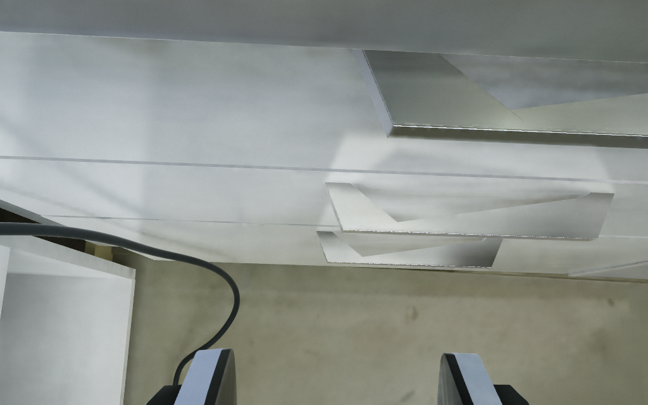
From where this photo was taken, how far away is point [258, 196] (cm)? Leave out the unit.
38.8

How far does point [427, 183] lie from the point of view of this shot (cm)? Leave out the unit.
33.5

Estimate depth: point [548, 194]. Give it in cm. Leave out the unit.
35.5

